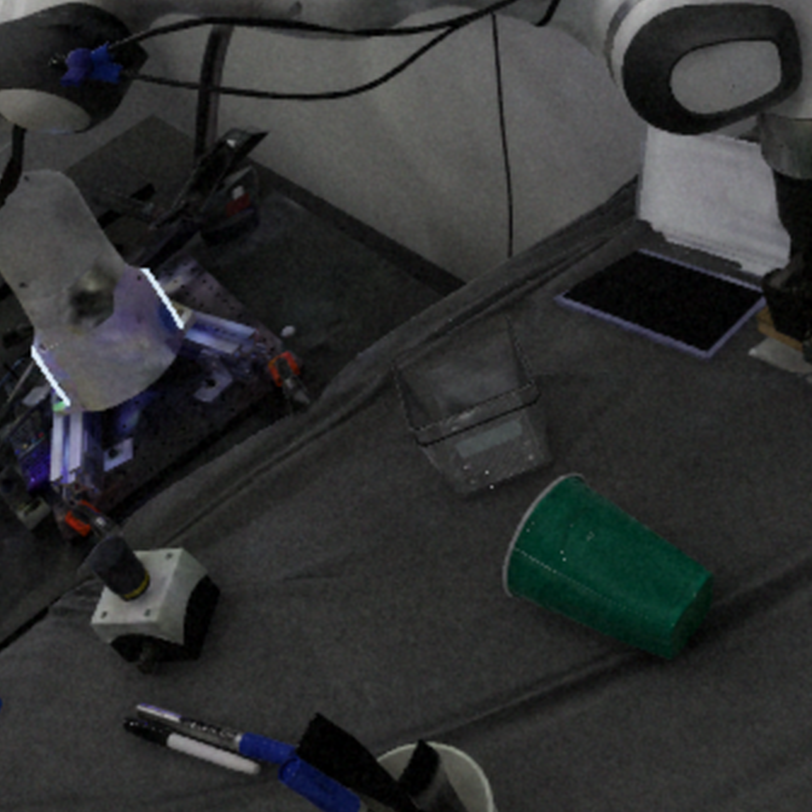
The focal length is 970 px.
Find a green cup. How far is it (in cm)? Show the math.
Pixel: (593, 537)
Endpoints: (522, 518), (687, 642)
Size in the image = √((687 - 522)² + (642 - 518)²) = 206 px
True size ≈ 13.8 cm
Depth = focal length × true size / size in the image = 970 × 13.8 / 206 = 65.0 cm
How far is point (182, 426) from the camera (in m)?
0.946
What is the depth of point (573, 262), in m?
0.949
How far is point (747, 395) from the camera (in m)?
0.781
